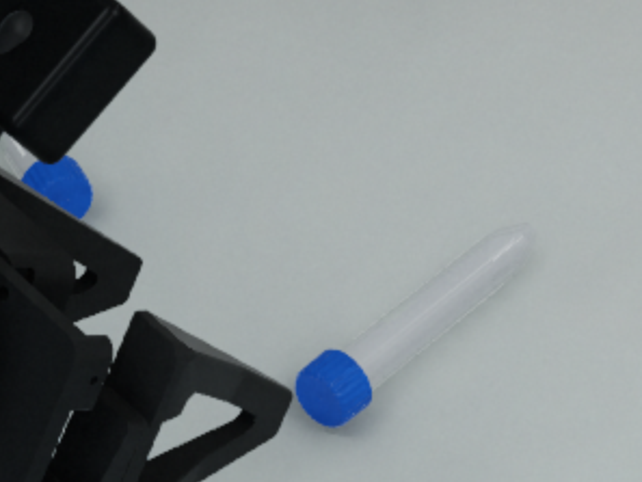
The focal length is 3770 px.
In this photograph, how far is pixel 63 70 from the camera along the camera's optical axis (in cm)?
91.3

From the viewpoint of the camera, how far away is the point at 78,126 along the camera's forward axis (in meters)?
0.93

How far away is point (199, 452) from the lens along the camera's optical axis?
0.99 meters

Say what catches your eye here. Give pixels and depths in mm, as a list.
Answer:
- blue capped tube (452, 305): 1166 mm

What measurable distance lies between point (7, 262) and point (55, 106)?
0.05 m

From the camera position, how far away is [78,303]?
104.6 centimetres

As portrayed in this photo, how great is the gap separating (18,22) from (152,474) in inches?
5.25

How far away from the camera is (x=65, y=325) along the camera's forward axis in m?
0.93

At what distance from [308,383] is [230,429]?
5.45 inches

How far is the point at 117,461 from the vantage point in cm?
94.6

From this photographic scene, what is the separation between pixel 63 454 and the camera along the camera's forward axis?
0.96 metres

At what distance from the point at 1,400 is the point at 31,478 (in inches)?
0.84

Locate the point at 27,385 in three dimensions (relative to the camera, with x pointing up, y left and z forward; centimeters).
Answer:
(-3.6, 7.3, 93.5)

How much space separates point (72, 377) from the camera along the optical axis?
92.6 cm

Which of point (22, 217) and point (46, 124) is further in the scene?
point (22, 217)

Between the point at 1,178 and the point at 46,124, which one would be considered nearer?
the point at 46,124

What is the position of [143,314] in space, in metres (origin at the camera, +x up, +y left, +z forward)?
(-0.018, 0.045, 0.950)
